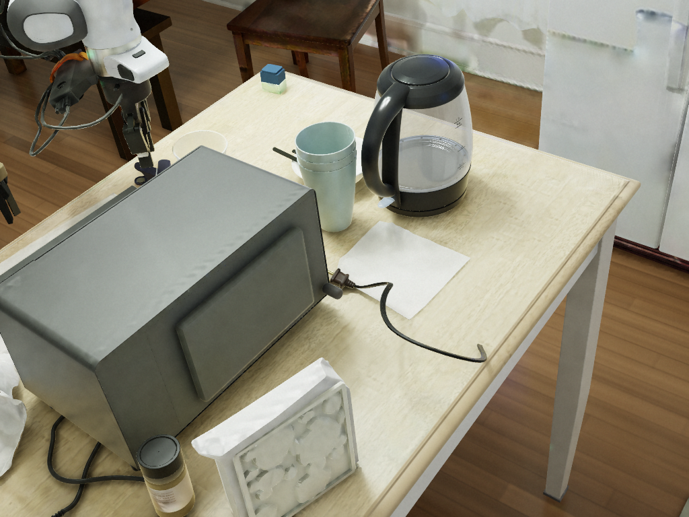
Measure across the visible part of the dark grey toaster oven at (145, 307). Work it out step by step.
True size ≈ 41.2 cm
Edges: (39, 398), (292, 181)
Apparent size = √((292 - 39)² + (398 - 181)²) = 333 px
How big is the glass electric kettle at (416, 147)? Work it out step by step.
True size ≈ 23.7 cm
Edges: (411, 210), (425, 53)
Apparent size = √((425 - 411)² + (210 - 53)²) = 158 px
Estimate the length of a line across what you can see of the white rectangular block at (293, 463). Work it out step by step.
True size ≈ 13.9 cm
Edges: (244, 498), (350, 424)
Apparent size = √((350 - 244)² + (498 - 424)²) = 129 px
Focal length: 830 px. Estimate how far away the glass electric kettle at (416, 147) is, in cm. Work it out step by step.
Distance from the camera = focal length × true size / apparent size = 830 × 23.7 / 158 = 124.5 cm
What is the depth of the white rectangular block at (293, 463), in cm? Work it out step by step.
Distance from the camera = focal length × true size / apparent size = 830 × 13.9 / 129 = 89.4 cm
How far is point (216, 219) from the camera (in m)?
1.011
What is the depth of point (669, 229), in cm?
226.6
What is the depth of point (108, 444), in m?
0.980
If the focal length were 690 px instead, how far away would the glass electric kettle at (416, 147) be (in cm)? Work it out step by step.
Distance from the camera = focal length × true size / apparent size = 690 × 23.7 / 158 = 103.5 cm
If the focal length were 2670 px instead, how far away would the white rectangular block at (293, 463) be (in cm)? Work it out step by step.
Distance from the camera = focal length × true size / apparent size = 2670 × 13.9 / 129 = 287.7 cm
